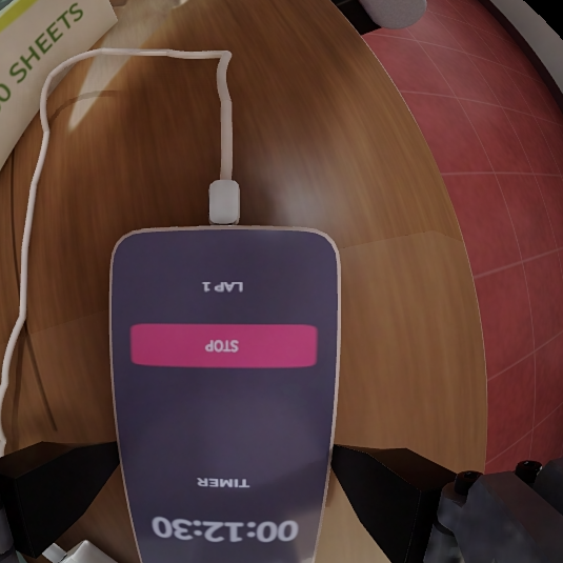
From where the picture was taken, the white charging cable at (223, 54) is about 10.2 cm away.
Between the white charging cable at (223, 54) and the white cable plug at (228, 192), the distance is 7.2 cm.
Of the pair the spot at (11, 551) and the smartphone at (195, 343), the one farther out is the smartphone at (195, 343).
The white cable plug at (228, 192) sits 9.3 cm from the camera.
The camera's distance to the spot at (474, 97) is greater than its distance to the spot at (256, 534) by 101.2 cm.
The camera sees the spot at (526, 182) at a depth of 107.7 cm.
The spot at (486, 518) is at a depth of 2.1 cm.
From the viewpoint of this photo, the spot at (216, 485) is 8.0 cm away.
